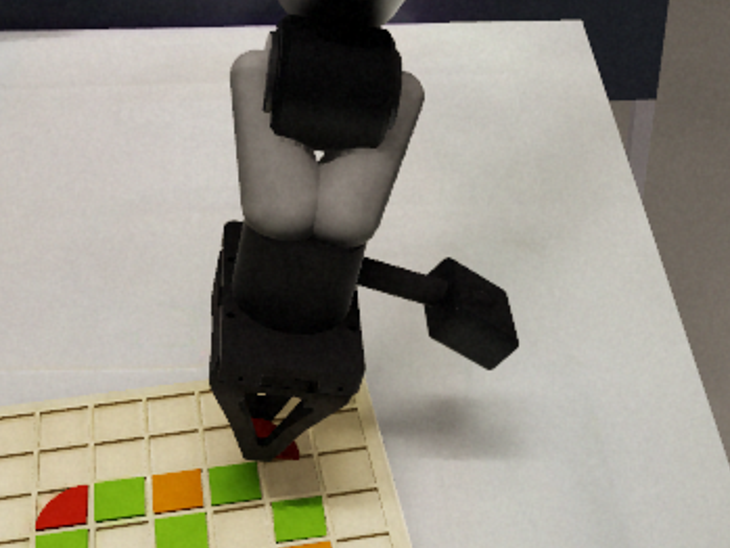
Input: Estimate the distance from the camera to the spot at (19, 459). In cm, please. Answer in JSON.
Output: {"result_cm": 66.8}
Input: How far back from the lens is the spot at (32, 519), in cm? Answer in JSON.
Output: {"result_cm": 63.2}
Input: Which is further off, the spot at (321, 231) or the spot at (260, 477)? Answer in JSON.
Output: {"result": "spot at (260, 477)"}
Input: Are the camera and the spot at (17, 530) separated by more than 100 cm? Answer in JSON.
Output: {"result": false}
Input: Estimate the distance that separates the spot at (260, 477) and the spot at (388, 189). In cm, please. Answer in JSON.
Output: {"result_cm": 18.7}
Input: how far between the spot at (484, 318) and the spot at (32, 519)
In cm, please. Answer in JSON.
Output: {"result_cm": 25.0}
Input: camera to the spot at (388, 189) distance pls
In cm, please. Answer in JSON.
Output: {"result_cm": 55.1}
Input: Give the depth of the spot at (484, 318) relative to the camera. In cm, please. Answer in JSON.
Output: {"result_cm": 58.7}
